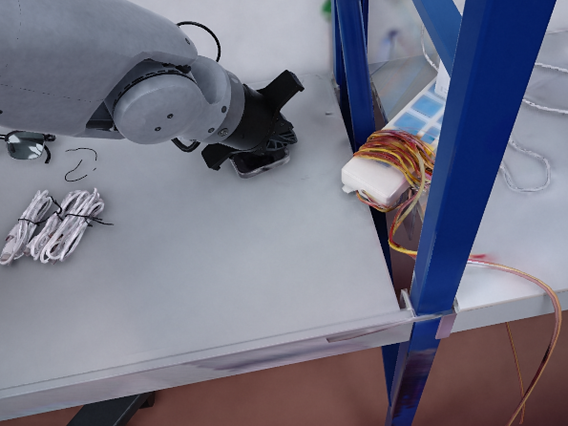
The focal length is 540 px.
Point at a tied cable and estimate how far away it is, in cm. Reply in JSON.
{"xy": [20, 243], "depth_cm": 61.3}
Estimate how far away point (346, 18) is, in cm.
65.2
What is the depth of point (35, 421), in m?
1.235
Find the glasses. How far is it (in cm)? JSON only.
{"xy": [17, 144], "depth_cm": 70.2}
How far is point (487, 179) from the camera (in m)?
0.378
